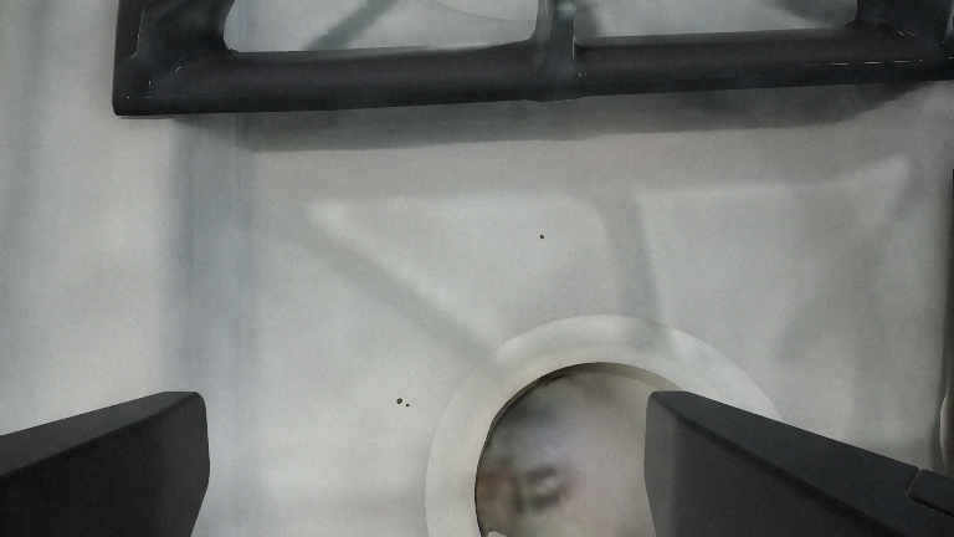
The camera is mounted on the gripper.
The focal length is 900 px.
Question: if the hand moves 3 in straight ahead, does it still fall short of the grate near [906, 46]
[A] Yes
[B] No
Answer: A

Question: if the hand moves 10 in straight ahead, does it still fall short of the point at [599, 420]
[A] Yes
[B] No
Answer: B

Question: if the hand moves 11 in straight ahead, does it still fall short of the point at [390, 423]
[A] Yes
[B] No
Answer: B

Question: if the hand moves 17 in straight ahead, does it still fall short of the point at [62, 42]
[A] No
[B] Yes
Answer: A

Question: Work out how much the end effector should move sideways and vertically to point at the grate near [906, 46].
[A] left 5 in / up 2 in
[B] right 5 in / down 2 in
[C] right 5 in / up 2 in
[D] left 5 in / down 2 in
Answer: C

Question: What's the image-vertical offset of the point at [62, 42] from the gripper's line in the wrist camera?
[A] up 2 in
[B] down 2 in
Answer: A

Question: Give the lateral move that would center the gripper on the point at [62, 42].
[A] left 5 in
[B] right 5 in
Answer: A

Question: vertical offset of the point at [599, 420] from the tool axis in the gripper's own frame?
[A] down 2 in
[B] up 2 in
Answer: A

